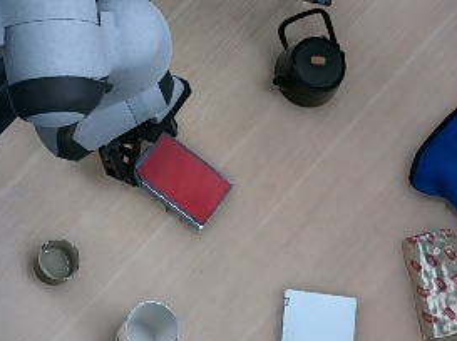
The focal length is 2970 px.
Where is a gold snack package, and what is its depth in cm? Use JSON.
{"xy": [431, 256], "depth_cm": 404.7}
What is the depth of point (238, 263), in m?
4.015
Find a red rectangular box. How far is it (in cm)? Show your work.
Location: (168, 173)
Edges: (144, 152), (217, 207)
Size in the image = sqrt((217 - 144)**2 + (207 - 152)**2) = 91 px
True size ~ 12.4 cm
Depth = focal length * true size / size in the image = 2970 * 12.4 / 91 = 404.7 cm
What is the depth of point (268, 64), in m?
4.083
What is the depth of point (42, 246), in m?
3.914
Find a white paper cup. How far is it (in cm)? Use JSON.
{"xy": [161, 326], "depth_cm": 392.9}
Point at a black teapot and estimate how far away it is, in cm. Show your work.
Location: (300, 97)
Edges: (306, 108), (316, 8)
Size in the image = sqrt((316 - 306)**2 + (108 - 8)**2) = 100 px
True size ~ 13.9 cm
Depth = focal length * true size / size in the image = 2970 * 13.9 / 100 = 412.8 cm
